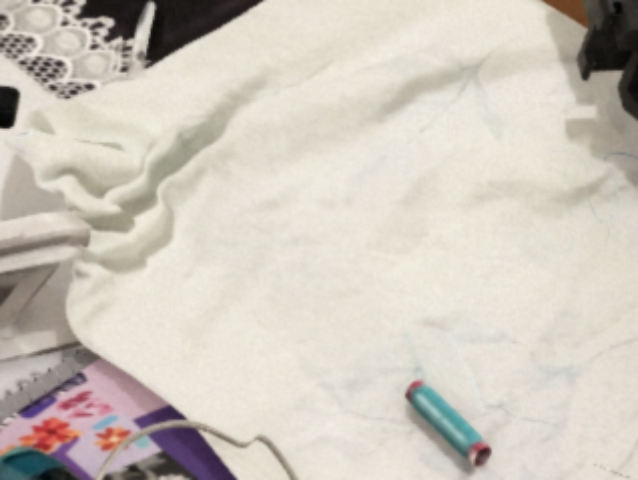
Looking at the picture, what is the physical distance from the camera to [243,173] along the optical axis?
183.9cm

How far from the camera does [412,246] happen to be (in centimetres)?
182.5

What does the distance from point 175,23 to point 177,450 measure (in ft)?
1.189

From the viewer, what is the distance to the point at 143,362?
1.702m

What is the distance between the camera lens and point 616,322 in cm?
180.4

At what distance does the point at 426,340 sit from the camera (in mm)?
1772

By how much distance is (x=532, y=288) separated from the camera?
1814 mm

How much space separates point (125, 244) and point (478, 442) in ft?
0.734

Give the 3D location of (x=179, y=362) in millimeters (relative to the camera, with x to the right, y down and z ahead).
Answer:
(-75, 66, 1710)

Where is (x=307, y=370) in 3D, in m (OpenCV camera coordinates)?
(-0.006, 0.071, 1.736)

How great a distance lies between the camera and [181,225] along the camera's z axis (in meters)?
1.794

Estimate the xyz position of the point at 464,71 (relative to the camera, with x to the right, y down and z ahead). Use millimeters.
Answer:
(89, -103, 1940)

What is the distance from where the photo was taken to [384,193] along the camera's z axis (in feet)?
6.079

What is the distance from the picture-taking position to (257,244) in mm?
1802
